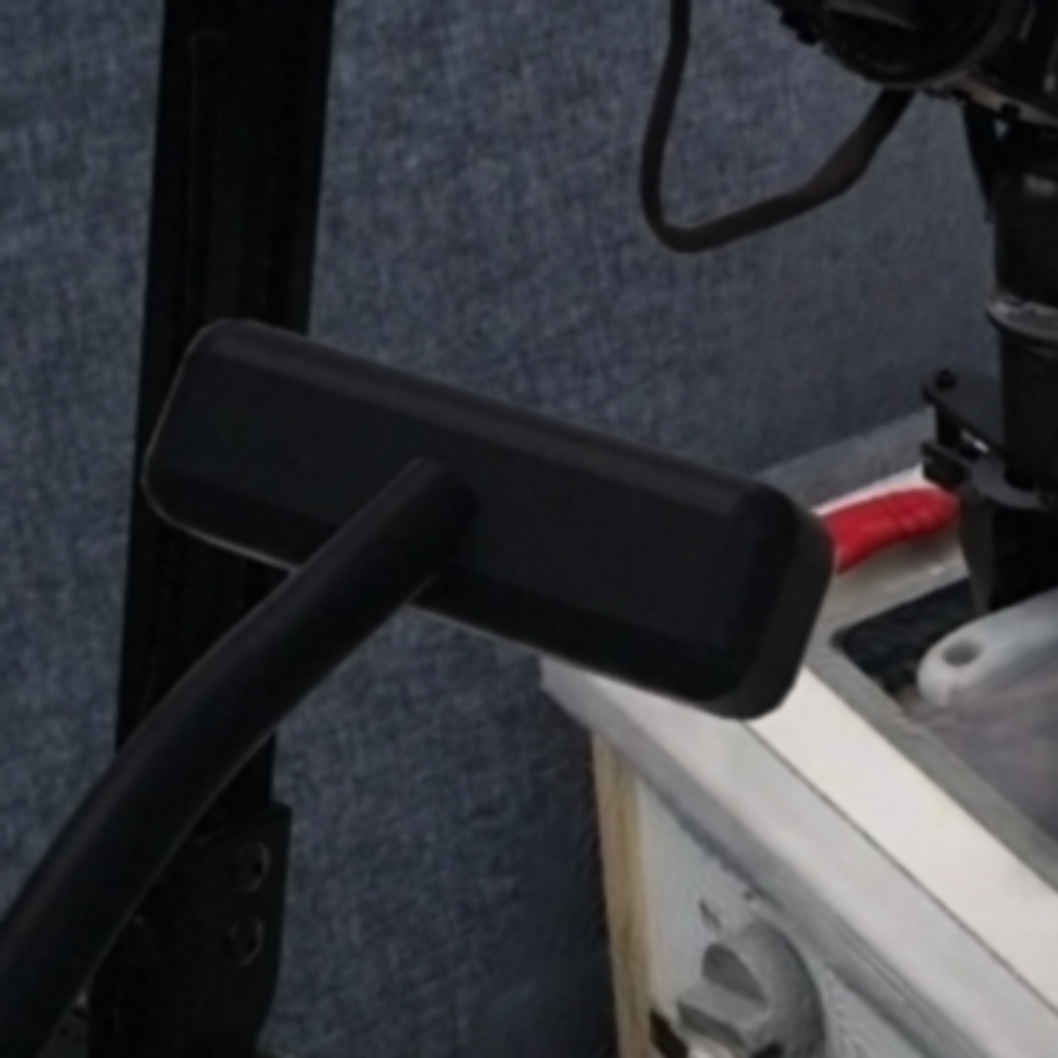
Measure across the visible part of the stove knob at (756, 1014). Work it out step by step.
True size ~ 2.8 cm
Edges: (730, 1049), (797, 963)
Apparent size = sqrt((797 - 730)**2 + (1049 - 963)**2) = 109 px
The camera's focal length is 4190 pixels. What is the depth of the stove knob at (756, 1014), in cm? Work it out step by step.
Depth = focal length * true size / apparent size = 4190 * 2.8 / 109 = 107.6 cm
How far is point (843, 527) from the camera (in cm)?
110.6
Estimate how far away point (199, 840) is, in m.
0.709
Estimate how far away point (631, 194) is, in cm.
124.6
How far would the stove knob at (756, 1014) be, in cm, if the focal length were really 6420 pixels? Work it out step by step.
Depth = focal length * true size / apparent size = 6420 * 2.8 / 109 = 164.9 cm
